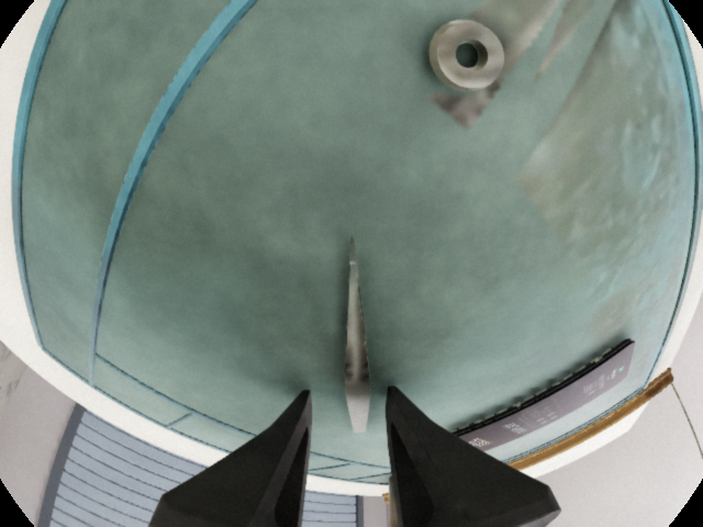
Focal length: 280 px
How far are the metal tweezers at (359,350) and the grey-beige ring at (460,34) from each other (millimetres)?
Roughly 73 mm
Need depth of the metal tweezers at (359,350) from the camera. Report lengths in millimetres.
Roughly 72 mm
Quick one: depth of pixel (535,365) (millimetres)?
Roughly 102 mm
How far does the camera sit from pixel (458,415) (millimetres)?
Roughly 131 mm
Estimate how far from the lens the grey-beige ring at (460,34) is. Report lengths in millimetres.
Roughly 32 mm
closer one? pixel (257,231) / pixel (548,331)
Pixel (257,231)
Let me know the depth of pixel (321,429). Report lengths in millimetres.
Roughly 137 mm
